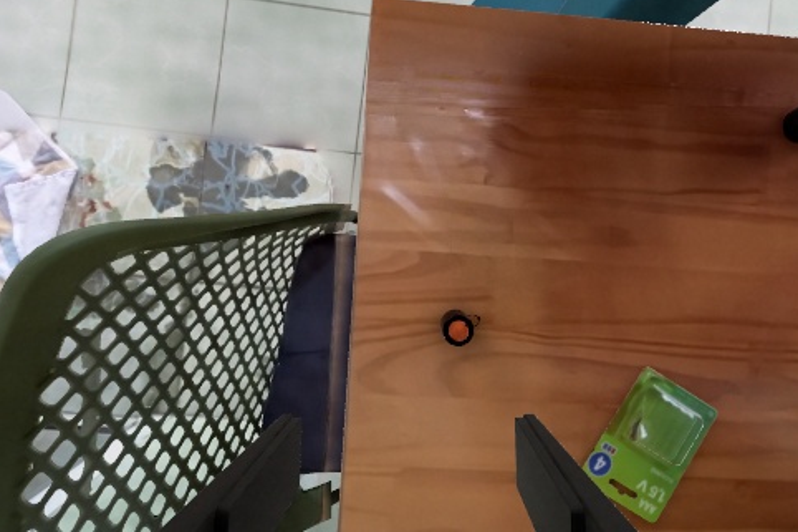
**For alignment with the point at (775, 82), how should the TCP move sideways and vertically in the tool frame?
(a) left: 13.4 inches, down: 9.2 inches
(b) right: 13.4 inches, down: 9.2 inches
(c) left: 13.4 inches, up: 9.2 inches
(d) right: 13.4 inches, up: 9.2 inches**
d

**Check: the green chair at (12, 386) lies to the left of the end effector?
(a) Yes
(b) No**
a

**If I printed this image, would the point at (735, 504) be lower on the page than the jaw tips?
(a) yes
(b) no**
a

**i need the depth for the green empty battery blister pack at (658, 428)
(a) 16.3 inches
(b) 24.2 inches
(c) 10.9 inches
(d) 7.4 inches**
c

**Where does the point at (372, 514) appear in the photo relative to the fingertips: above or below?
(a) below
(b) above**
a

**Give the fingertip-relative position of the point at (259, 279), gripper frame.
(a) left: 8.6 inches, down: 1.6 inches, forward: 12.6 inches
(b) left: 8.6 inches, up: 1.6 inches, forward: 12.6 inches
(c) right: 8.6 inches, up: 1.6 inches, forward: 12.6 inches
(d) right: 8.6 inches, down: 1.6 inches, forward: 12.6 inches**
b

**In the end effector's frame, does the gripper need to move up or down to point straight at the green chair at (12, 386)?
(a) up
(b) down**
b

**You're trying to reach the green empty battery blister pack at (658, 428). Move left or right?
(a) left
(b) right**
b

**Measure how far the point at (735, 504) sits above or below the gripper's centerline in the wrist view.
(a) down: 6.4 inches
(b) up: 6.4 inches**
a

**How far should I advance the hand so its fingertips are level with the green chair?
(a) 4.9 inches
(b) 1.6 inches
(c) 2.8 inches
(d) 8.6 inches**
a

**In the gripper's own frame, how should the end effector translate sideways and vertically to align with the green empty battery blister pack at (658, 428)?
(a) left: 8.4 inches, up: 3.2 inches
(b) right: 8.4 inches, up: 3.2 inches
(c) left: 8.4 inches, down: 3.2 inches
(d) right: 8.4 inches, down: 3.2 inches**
d

